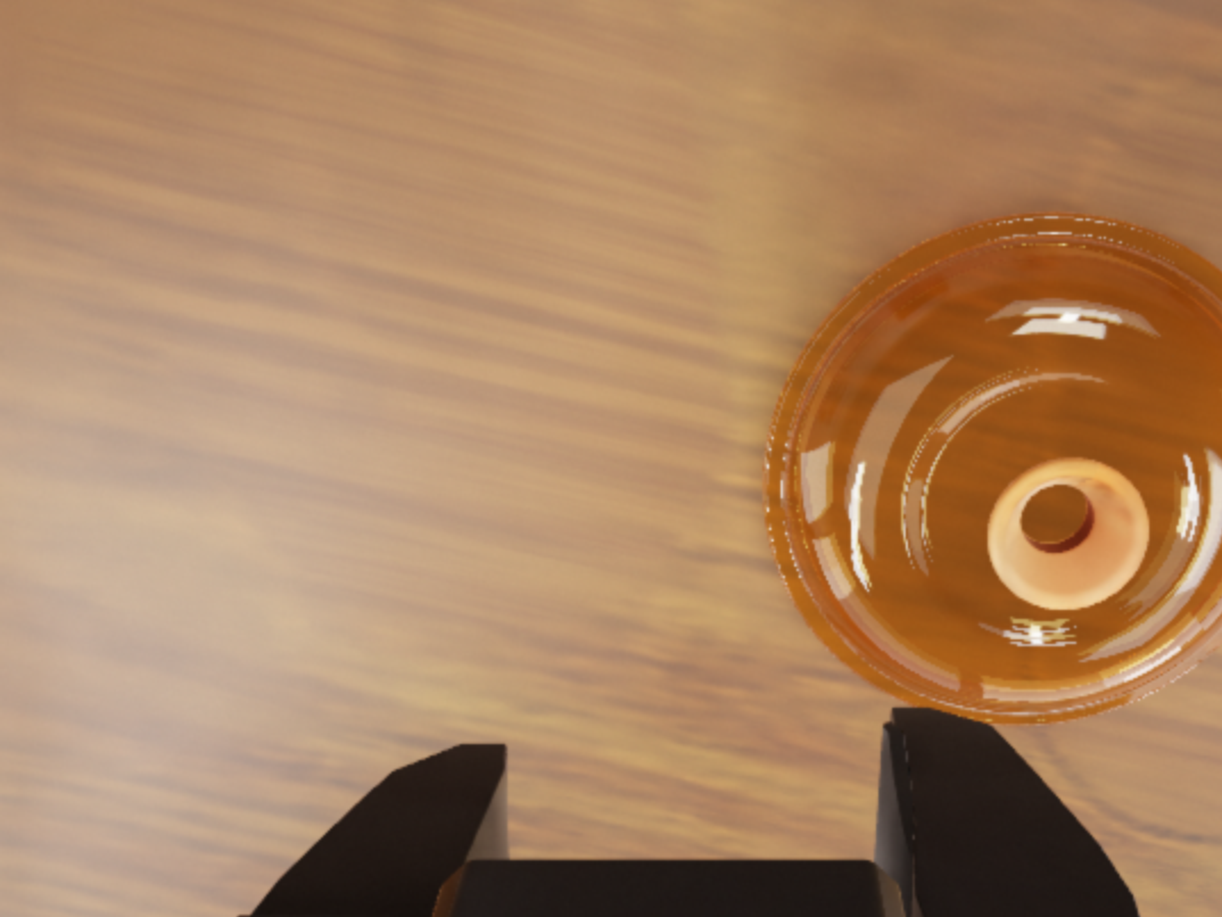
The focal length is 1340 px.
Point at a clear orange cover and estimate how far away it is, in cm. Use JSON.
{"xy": [970, 463], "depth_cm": 20.2}
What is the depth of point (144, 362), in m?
0.21
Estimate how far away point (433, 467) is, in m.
0.22
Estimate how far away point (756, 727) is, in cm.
23.2
